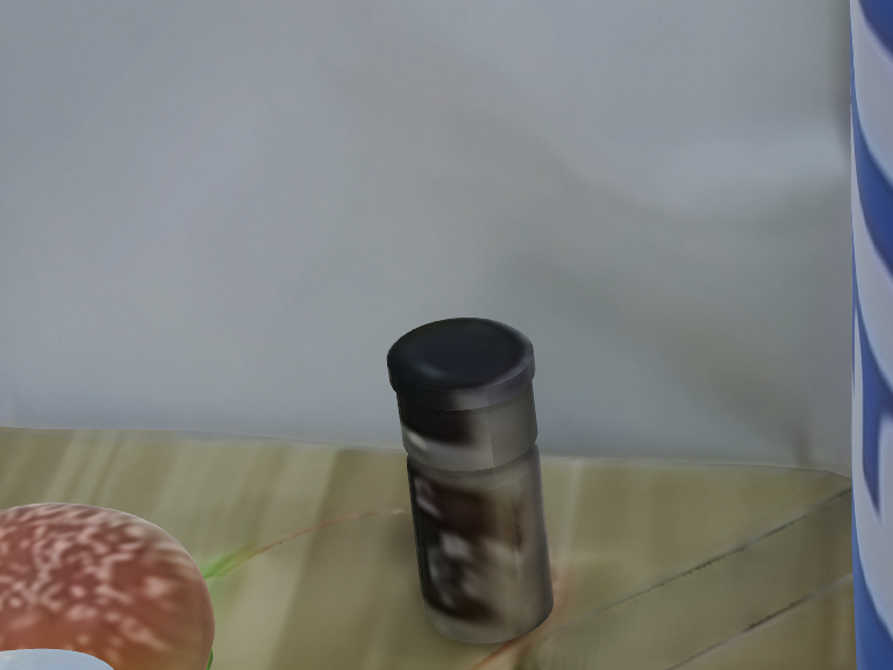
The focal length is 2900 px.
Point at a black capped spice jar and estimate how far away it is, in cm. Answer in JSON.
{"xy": [470, 564], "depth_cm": 92.8}
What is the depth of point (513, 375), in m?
0.896
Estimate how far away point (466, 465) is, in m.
0.909
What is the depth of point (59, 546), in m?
0.861
